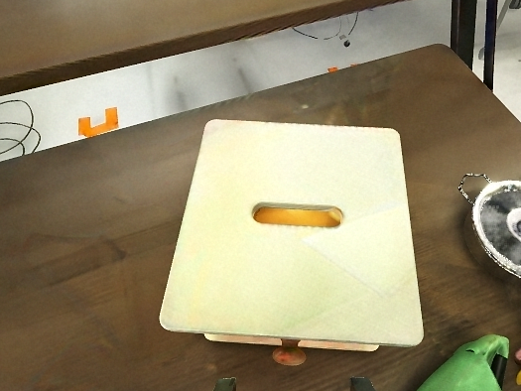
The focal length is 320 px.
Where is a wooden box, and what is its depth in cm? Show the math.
Location: (299, 170)
Endpoints: (289, 364), (301, 124)
Size in the image = √((301 − 289)² + (364 − 124)²) = 240 px
Real size ≈ 16.8 cm
Depth = focal length × real size ÷ size in the image = 320 × 16.8 ÷ 240 = 22.4 cm
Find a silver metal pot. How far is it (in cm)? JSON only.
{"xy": [502, 271], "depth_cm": 28.6}
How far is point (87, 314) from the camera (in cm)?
28.2
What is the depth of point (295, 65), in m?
1.463
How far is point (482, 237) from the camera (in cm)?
28.6
